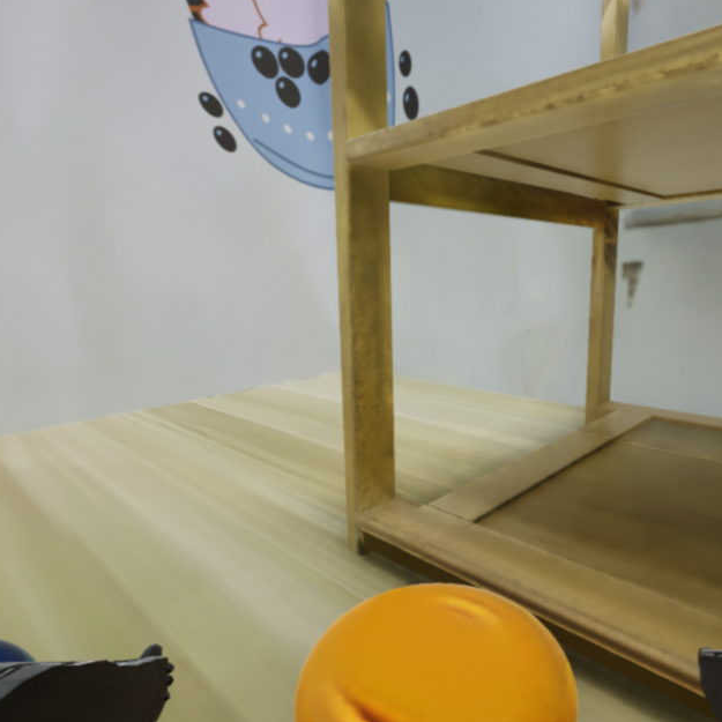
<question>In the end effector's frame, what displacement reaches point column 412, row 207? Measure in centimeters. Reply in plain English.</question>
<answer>To touch point column 412, row 207, the robot must shift its gripper 2.1 cm left, 23.2 cm up and 37.1 cm forward.</answer>
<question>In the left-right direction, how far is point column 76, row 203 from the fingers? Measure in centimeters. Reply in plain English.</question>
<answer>Taken left-right from the claw, point column 76, row 203 is located 27.4 cm left.</answer>
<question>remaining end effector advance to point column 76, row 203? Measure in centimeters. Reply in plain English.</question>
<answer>Measured along the approach axis, the fingertips are short of point column 76, row 203 by 29.3 cm.</answer>
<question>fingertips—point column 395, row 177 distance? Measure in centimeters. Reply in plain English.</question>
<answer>Distance from the fingertips to point column 395, row 177: 16.4 cm.</answer>
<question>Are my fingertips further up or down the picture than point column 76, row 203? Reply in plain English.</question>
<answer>In the picture, the fingertips appear further down.</answer>
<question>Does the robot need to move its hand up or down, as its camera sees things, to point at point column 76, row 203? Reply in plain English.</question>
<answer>Pointing the TCP at point column 76, row 203 means moving it in the image up.</answer>
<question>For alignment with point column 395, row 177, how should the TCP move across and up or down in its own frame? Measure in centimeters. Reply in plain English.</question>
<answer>The in-plane displacement from the gripper axis to point column 395, row 177 amounts to 1.4 cm left and 12.9 cm up.</answer>
